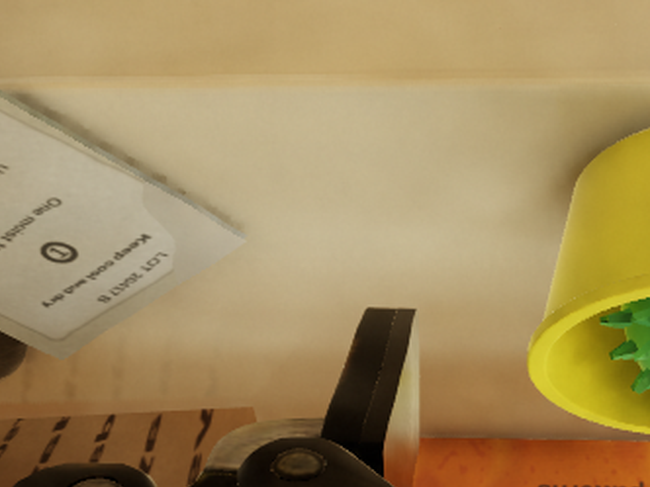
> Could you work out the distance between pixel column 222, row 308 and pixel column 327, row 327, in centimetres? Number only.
2.3
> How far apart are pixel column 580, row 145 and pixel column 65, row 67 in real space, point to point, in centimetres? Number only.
8.7
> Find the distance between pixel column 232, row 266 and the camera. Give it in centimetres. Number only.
24.9
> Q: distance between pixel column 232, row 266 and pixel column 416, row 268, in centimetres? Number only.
3.8
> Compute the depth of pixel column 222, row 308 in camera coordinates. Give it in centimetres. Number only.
26.5
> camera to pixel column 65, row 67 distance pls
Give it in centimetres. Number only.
20.6
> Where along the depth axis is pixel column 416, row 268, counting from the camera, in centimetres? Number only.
24.1
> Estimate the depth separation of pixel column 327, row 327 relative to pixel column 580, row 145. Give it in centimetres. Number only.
6.8
